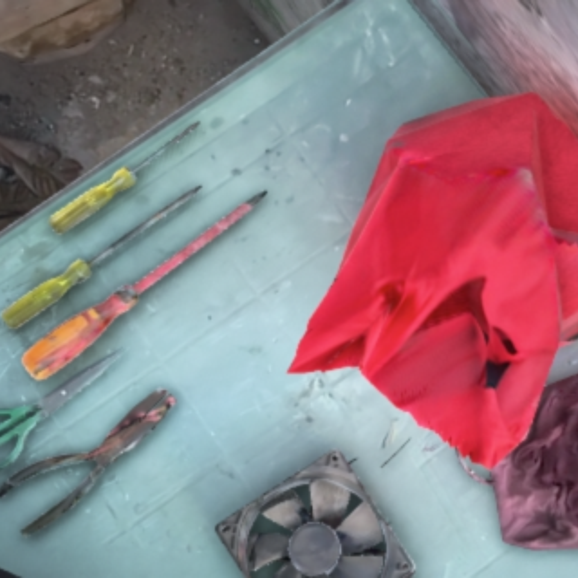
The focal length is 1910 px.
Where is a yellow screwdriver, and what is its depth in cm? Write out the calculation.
Location: (31, 300)
Edges: (5, 322), (202, 187)
Size in the image = √((202 − 5)² + (322 − 187)²) = 239 px
Actual size ≈ 20.1 cm
Depth = focal length × actual size / size in the image = 1910 × 20.1 / 239 = 160.6 cm
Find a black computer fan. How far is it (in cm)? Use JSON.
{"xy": [327, 483], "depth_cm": 156.8}
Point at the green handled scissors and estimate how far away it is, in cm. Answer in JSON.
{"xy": [44, 409], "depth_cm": 160.0}
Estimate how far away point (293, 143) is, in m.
1.666
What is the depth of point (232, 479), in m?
1.592
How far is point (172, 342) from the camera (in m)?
1.620
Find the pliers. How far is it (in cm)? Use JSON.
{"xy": [111, 447], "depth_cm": 158.8}
